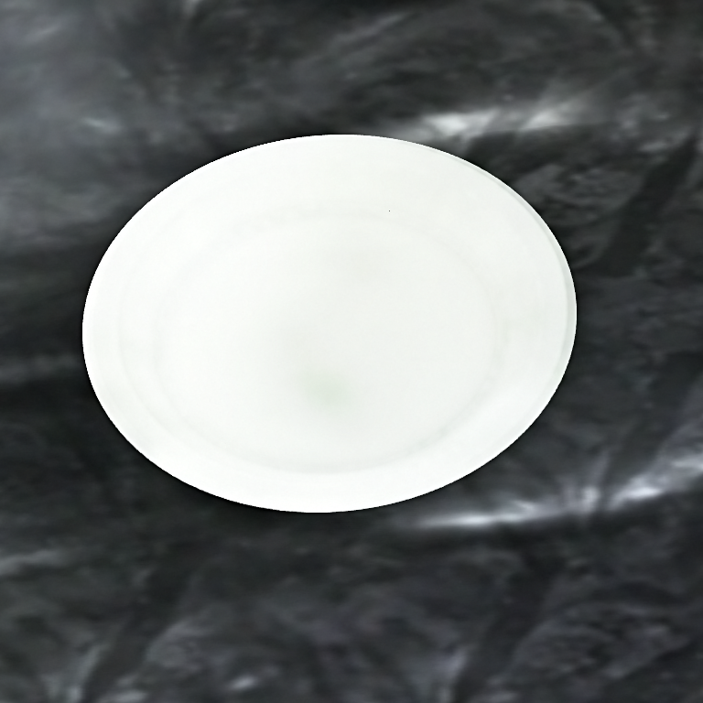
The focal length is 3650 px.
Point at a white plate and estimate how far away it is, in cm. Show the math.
Location: (307, 338)
Edge pixels: (82, 323), (576, 323)
Span in the image = 576 - 82 = 494 px
True span ≈ 23.0 cm
Depth = focal length * true span / span in the image = 3650 * 23.0 / 494 = 169.9 cm
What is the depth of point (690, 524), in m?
1.625
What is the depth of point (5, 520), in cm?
165.8
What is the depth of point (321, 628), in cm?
160.5
